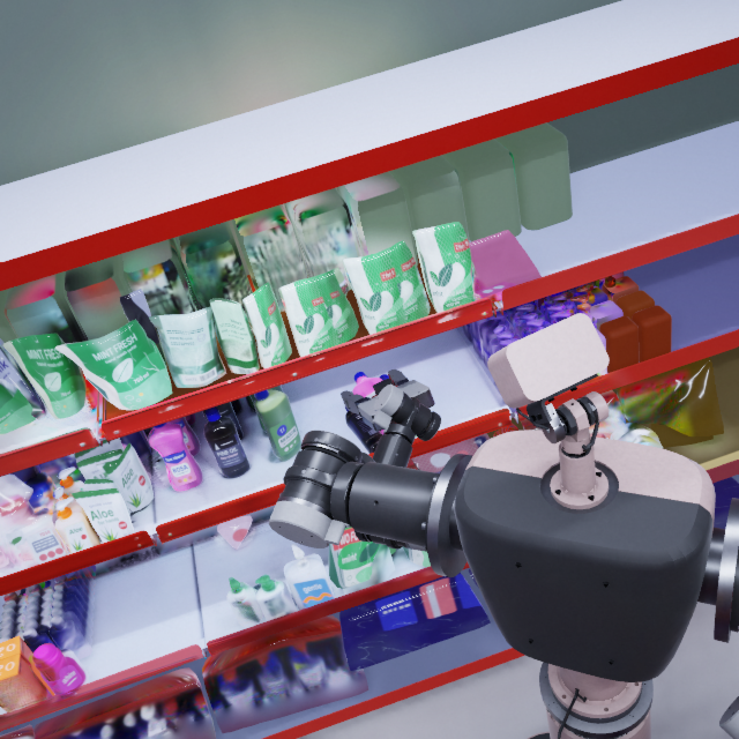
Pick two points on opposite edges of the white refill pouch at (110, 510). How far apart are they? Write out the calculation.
Actual size ≈ 9.4 cm
Opposite edges: (87, 518), (125, 505)
Size in pixels = √((125 - 87)² + (518 - 505)²) = 40 px
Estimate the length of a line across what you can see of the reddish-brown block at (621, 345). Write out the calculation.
Actual size ≈ 11.8 cm
Opposite edges: (616, 318), (626, 367)
Size in pixels = √((626 - 616)² + (367 - 318)²) = 50 px
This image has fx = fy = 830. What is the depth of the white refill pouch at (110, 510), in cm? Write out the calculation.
Depth = focal length × actual size / size in pixels = 830 × 9.4 / 40 = 195.1 cm
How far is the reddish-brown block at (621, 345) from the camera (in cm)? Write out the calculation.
Depth = focal length × actual size / size in pixels = 830 × 11.8 / 50 = 195.9 cm
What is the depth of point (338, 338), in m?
1.74
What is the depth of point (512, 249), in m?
1.70
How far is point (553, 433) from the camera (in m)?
0.92
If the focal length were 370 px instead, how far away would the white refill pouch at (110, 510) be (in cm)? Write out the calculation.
Depth = focal length × actual size / size in pixels = 370 × 9.4 / 40 = 87.0 cm
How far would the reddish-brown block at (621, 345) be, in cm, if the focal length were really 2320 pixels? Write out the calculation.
Depth = focal length × actual size / size in pixels = 2320 × 11.8 / 50 = 547.5 cm
